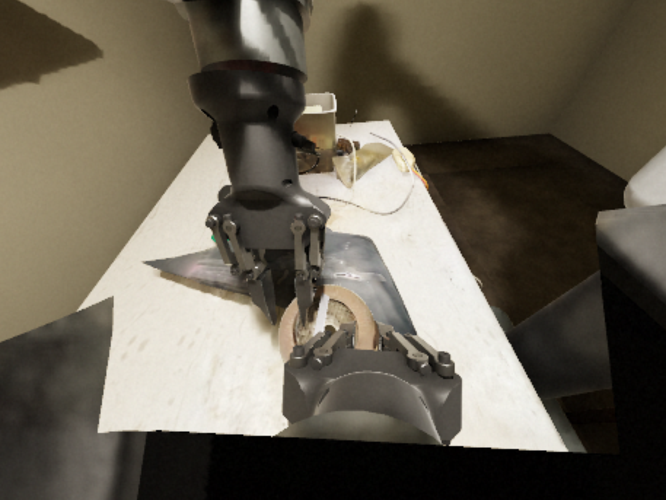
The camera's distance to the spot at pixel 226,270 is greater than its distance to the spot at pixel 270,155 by 23.2 cm.
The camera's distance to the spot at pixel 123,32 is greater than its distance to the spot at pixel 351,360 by 59.9 cm.
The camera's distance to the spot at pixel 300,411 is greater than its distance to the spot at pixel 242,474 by 9.1 cm.
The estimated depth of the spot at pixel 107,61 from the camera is 66.8 cm.
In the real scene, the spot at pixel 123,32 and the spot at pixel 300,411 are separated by 117.8 cm, point to point.
